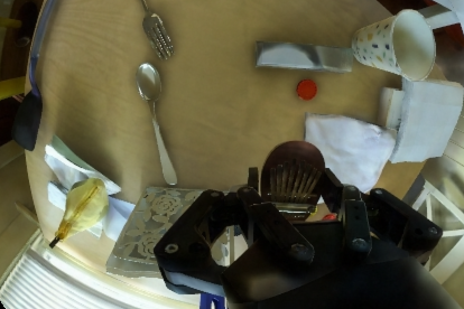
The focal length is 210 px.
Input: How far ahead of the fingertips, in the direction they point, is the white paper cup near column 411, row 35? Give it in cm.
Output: 7.5 cm
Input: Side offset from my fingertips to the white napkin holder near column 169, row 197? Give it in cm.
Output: 16.4 cm left
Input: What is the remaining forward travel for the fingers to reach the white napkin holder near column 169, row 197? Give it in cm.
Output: 11.4 cm
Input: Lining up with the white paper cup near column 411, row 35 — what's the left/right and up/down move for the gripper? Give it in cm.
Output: 19.0 cm right; 16.3 cm up
